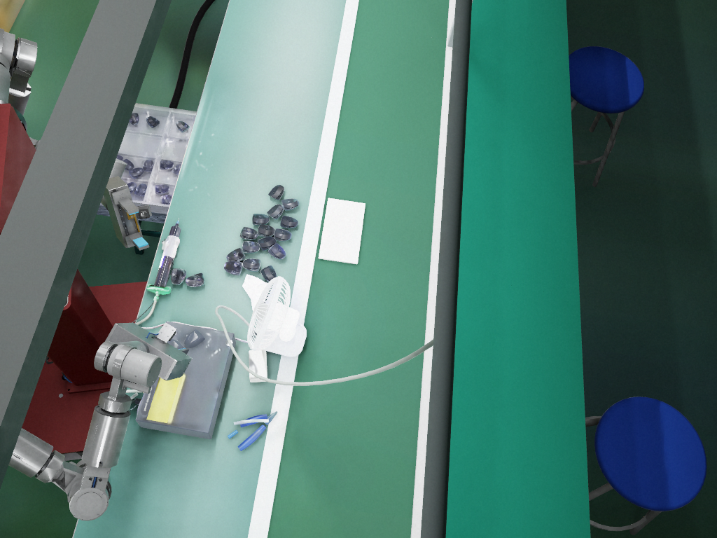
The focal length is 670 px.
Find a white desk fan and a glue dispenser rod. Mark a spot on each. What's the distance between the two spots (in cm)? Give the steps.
White desk fan: pixel (292, 334), depth ≈ 155.1 cm
Glue dispenser rod: pixel (163, 268), depth ≈ 163.4 cm
Offset in the image plane ≈ 35.8 cm
Depth offset = 163.4 - 155.1 = 8.3 cm
Straight-line distance = √(offset in the image plane² + depth offset²) = √(35.8² + 8.3²) = 36.7 cm
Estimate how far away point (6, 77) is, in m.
1.316
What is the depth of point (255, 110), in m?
1.919
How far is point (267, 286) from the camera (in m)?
1.475
